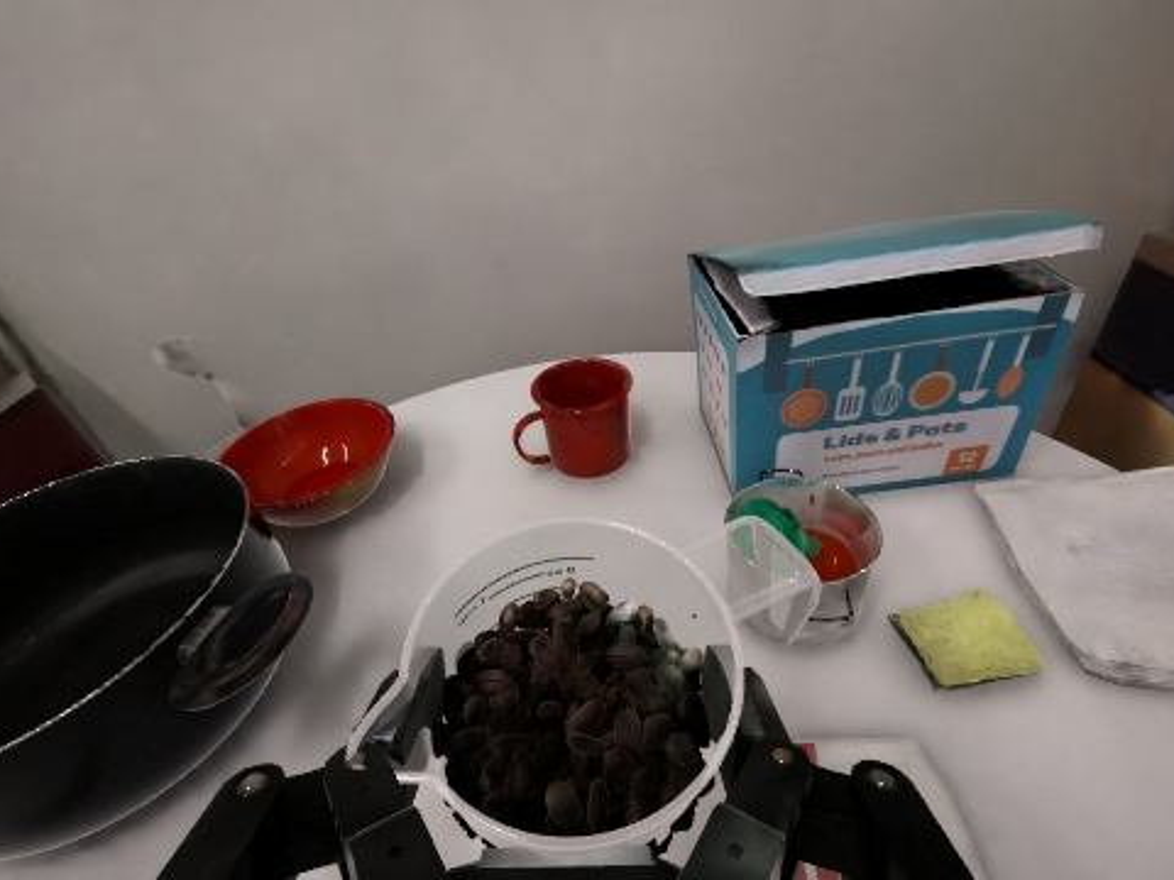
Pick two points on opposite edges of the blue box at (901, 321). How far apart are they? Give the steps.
Actual size: about 20.7 cm
Edge pixels: (889, 223), (922, 486)
Size in the image = sqrt((922 - 889)^2 + (486 - 223)^2) = 265 px
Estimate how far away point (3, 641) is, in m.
0.425
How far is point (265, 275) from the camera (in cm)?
84.5
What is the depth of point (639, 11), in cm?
66.7
